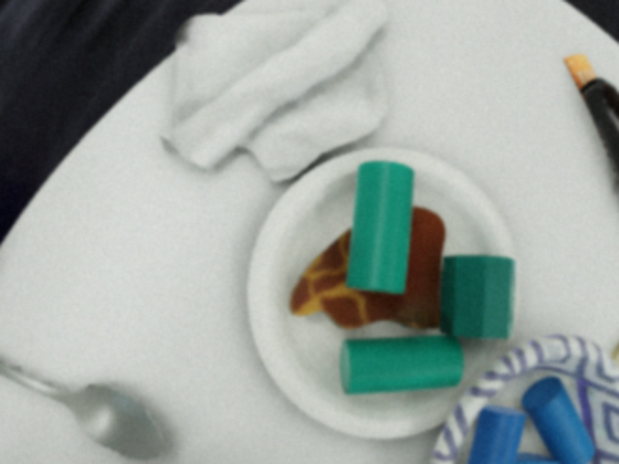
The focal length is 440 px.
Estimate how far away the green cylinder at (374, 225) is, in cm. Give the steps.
Physical size ≈ 2.7 cm
Endpoints: (352, 223), (411, 229)
Apparent size = √((411 - 352)² + (229 - 223)²) = 59 px
Depth = focal length · physical size / apparent size = 440 · 2.7 / 59 = 20.1 cm
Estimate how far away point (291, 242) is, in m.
0.219
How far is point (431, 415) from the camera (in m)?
0.214
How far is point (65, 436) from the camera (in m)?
0.230
